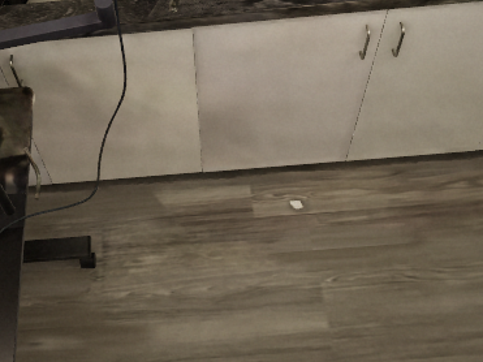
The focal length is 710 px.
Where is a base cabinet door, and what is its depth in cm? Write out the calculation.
Position in the image: (275, 106)
Opposite edges: (198, 98), (365, 85)
Span in pixels = sqrt((365 - 198)^2 + (98 - 85)^2) = 168 px
Actual span ≈ 44.7 cm
Depth = focal length * actual span / span in pixels = 710 * 44.7 / 168 = 188.9 cm
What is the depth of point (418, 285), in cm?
212.2
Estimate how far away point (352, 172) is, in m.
2.34
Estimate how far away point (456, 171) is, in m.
2.31
